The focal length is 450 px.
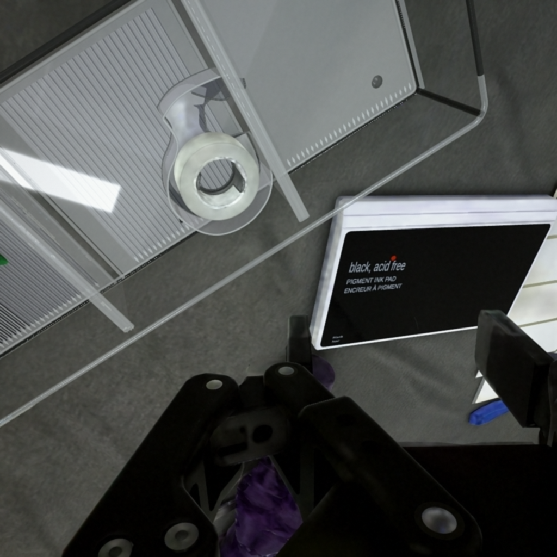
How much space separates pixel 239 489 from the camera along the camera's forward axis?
0.399 metres

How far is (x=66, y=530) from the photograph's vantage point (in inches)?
15.45

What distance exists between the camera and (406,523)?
66 millimetres

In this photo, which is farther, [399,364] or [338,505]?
[399,364]

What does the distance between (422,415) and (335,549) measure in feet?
1.491

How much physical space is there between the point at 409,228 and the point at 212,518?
25.1 cm

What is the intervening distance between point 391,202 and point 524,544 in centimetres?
25.3

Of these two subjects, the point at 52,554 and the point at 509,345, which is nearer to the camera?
the point at 509,345

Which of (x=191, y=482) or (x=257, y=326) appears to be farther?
(x=257, y=326)

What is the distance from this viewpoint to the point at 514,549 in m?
0.068

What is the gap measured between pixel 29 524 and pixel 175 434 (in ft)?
1.221

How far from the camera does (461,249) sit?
0.341 meters

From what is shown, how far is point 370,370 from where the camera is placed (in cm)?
41.3

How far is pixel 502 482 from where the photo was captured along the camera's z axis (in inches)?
3.20

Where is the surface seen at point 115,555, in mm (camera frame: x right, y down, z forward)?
(-25, 42, 68)

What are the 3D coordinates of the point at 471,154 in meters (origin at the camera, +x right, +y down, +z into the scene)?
(0.136, -0.087, 0.316)

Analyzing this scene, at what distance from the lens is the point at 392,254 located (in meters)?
0.320
